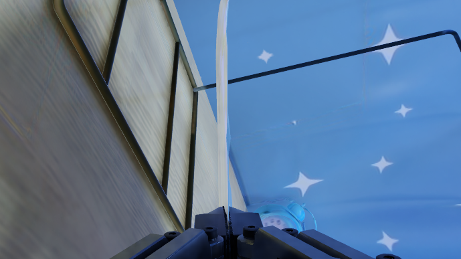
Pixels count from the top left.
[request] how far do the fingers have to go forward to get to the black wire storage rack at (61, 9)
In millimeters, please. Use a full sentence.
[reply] To be level with the black wire storage rack at (61, 9), the gripper must still advance 45 millimeters.
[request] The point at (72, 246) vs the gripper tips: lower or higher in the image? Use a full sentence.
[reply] In the image, the point at (72, 246) appears lower than the gripper tips.
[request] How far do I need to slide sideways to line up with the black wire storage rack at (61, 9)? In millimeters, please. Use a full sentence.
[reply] The lateral offset of the black wire storage rack at (61, 9) from the gripper fingertips is 89 millimeters left.
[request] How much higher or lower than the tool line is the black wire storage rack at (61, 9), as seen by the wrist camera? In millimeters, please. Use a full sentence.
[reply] Measured in the wrist cam image, the black wire storage rack at (61, 9)'s vertical distance from the end effector's aim line is 102 millimeters up.
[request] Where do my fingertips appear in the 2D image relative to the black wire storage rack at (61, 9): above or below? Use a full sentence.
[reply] The fingertips appear below the black wire storage rack at (61, 9) in the 2D image.
